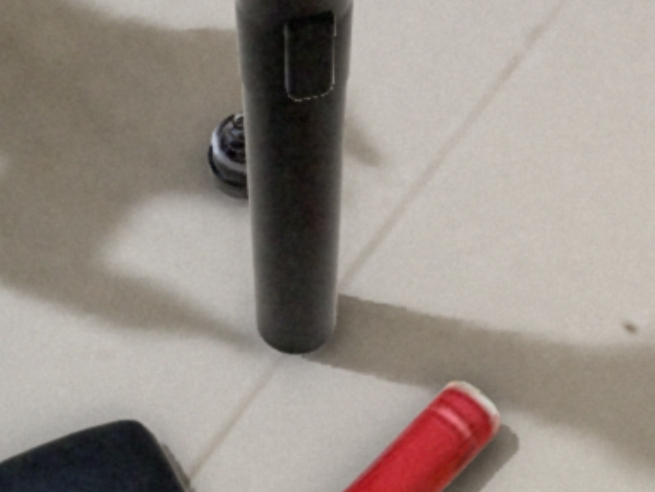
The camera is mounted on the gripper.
Tell me if the point at (182, 491) is beyond 20 cm from the camera. True or false?

True

The point at (439, 395) from the point at (182, 491), distance, in centimeters?

Around 8.8 cm.

Checking: how far is the point at (96, 453) from my camera right now, in centimeters?

It's about 46.1 cm away.

For this image, is the point at (439, 395) less than 100 cm away from the camera? True or false?

True

